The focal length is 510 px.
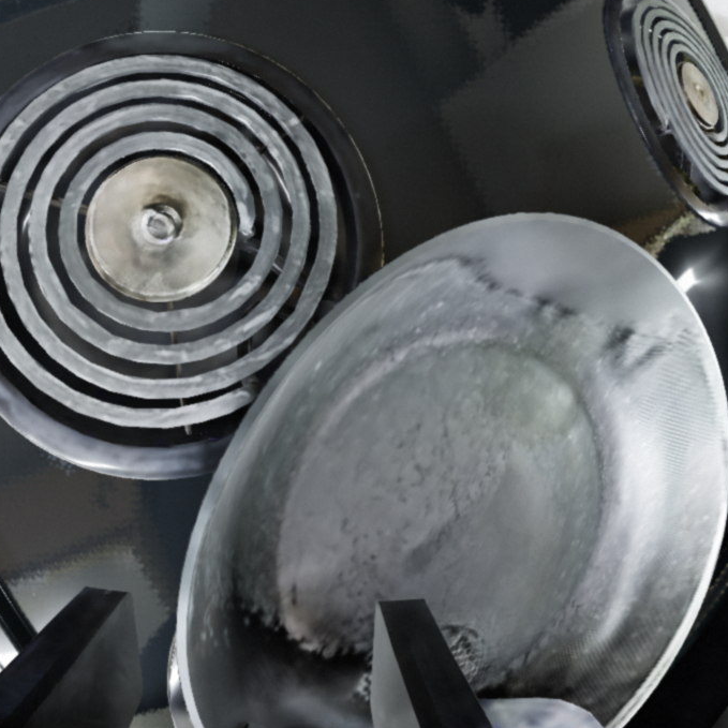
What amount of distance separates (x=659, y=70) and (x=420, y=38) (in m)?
0.225

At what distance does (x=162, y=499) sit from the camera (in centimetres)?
18.4

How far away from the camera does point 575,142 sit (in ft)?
0.890

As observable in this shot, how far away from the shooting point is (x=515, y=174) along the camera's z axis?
250 millimetres

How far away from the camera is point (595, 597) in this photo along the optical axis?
25.0 cm

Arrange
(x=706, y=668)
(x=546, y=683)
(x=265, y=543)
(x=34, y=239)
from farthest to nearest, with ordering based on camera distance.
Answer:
(x=706, y=668)
(x=546, y=683)
(x=265, y=543)
(x=34, y=239)

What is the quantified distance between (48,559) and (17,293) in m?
0.106

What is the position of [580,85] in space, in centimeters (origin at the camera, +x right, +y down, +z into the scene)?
(14.9, -17.4, 27.8)

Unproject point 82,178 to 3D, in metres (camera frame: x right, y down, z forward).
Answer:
(-0.102, -0.066, 0.155)

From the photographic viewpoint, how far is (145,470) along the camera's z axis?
0.576 ft

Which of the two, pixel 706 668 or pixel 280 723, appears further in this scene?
pixel 706 668

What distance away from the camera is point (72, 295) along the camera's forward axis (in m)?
0.192

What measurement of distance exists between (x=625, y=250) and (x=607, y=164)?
141mm

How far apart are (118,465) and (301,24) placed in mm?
212

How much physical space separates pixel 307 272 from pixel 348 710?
0.203 m

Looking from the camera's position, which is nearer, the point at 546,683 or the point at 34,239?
the point at 34,239

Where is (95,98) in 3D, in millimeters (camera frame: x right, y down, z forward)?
(-101, -100, 155)

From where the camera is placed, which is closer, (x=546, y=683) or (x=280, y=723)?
(x=280, y=723)

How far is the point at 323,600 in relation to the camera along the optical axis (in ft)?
0.633

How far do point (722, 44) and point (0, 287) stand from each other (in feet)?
2.184

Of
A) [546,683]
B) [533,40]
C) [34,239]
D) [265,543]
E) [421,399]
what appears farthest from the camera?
[533,40]

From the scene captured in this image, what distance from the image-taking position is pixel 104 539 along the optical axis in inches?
6.86

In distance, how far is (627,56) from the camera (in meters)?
0.350
